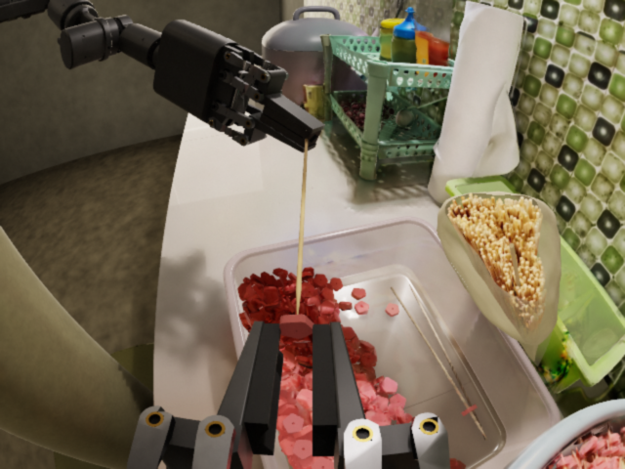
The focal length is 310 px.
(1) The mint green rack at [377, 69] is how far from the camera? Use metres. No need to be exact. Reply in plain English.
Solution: From where the picture was taken, the mint green rack at [377, 69] is about 0.38 metres away.
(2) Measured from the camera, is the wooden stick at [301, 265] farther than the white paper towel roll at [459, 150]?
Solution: nope
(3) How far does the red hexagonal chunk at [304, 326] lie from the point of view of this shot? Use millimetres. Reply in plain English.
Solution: From the lens, the red hexagonal chunk at [304, 326] is about 129 millimetres away.
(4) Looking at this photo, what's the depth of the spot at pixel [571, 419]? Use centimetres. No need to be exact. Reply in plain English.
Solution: The distance between the lens and the spot at pixel [571, 419] is 14 centimetres.
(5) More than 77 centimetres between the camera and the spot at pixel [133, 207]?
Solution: yep
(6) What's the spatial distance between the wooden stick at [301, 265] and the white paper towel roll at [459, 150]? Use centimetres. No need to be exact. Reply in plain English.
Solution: The actual distance between the wooden stick at [301, 265] and the white paper towel roll at [459, 150] is close to 36 centimetres.
